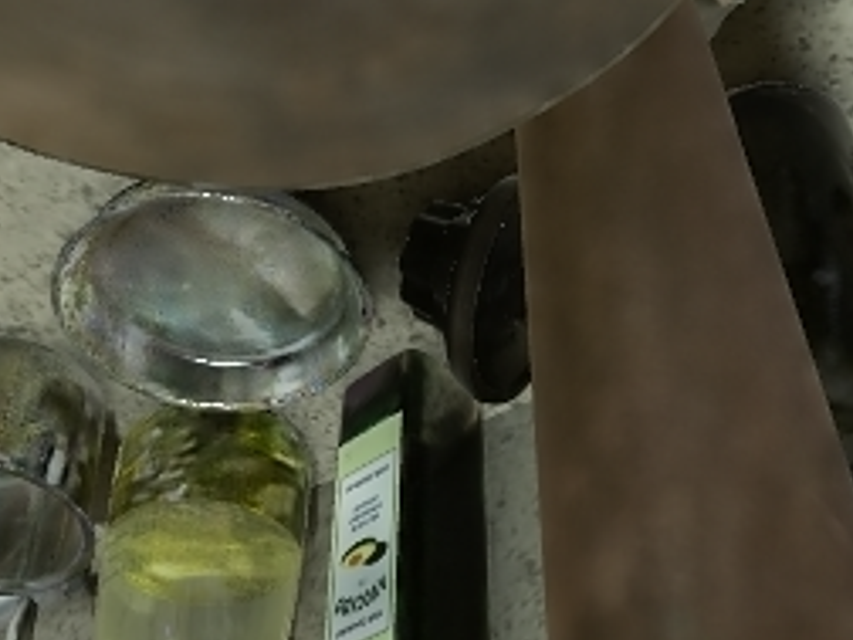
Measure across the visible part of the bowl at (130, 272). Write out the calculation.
Actual size ≈ 13.3 cm
Edges: (51, 287), (372, 309)
Size in pixels = √((372 - 51)² + (309 - 287)²) = 322 px
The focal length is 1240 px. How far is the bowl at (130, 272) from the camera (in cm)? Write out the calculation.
Depth = focal length × actual size / size in pixels = 1240 × 13.3 / 322 = 51.2 cm
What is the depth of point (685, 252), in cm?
18.6
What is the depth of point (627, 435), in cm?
16.2
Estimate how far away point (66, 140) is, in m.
0.145
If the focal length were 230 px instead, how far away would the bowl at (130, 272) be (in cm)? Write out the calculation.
Depth = focal length × actual size / size in pixels = 230 × 13.3 / 322 = 9.5 cm
